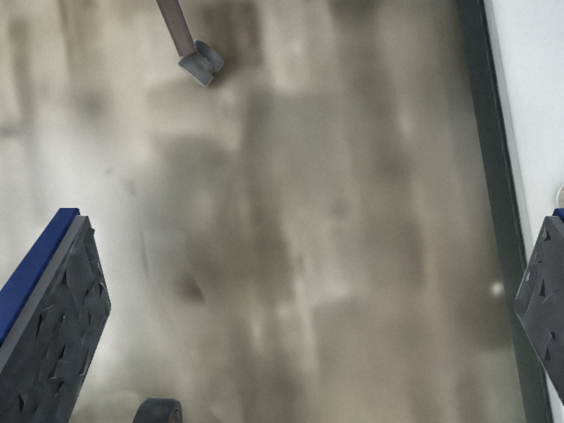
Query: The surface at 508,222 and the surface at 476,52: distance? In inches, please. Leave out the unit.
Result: 10.0
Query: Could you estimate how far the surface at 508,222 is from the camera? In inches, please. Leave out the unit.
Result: 29.6
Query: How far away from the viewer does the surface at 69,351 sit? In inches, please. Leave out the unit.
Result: 3.6
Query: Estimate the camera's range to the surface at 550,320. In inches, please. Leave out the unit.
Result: 3.8
